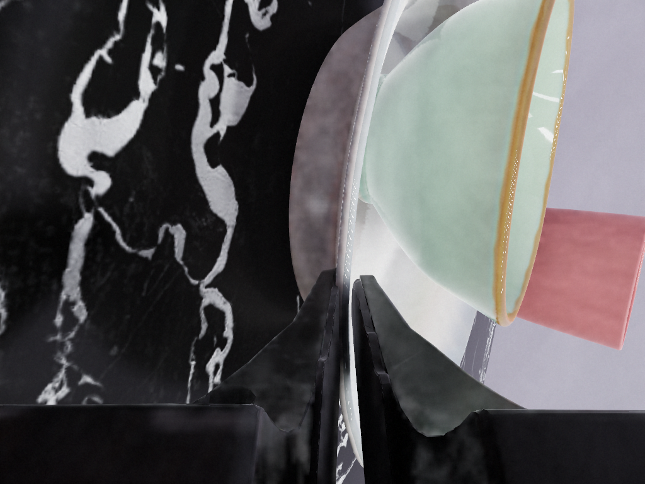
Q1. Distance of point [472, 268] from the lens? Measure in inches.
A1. I'd estimate 6.9 inches.

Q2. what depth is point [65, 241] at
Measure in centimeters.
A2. Point [65, 241] sits about 13.3 centimeters away.

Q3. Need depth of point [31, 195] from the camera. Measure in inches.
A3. Depth: 4.9 inches.

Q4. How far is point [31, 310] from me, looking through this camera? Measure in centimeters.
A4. The depth is 12.9 centimeters.

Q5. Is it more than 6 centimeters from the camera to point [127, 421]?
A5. No.

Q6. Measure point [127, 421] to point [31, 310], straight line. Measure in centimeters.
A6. It comes to 10.7 centimeters.

